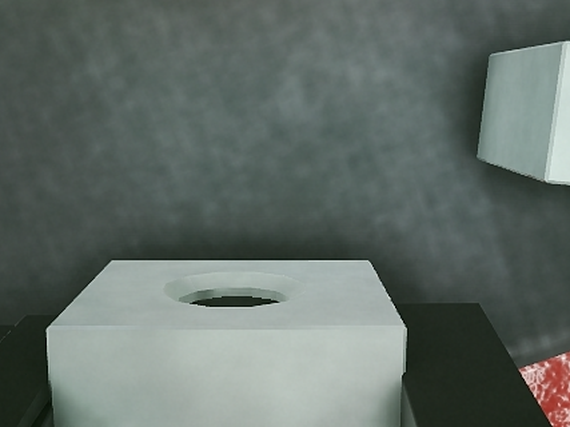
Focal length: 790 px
Q1. Can you tell me whether the point at [503, 374] or the point at [88, 259] is closer to the camera?
A1. the point at [503, 374]

Q2. Depth of the point at [550, 7] from the viewer in cm? Round it. Spell it out.
A2. ten centimetres

Q3. Give an estimate of the distance between the point at [503, 374] and the point at [88, 259]. Report lengths in cm. Round it. Spell it out.
A3. six centimetres

Q4. Camera distance of the point at [533, 58] in cm? Round it. Spell it out.
A4. eight centimetres

Q5. If I drew a straight line from the point at [533, 58] to the point at [2, 159], how long would it be in cm? Round it. Spell it out.
A5. six centimetres

Q6. Distance from camera to the point at [2, 159]: does it exceed 20 centimetres? True or false?
A6. false

Q7. what is distance of the point at [482, 127] to the camera
Report lengths in cm. Round it. Spell it out.
A7. ten centimetres

Q8. If I'm looking through this camera, how far away is the point at [168, 252] in cm? Round it. Spell it out.
A8. ten centimetres

